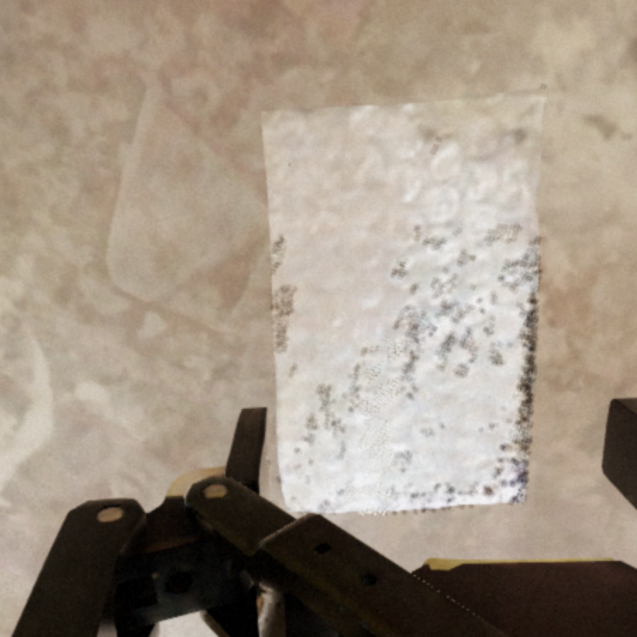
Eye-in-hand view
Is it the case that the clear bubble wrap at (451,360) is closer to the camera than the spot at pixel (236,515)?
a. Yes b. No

b

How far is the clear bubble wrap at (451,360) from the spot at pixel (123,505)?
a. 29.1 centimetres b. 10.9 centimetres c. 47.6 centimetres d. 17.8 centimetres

b

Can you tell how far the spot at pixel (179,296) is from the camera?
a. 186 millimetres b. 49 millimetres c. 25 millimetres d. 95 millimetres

a

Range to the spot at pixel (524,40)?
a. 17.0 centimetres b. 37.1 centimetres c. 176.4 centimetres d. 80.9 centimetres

a

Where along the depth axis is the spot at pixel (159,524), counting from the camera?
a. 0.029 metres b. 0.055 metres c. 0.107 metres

c

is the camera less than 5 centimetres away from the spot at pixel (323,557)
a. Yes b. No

b

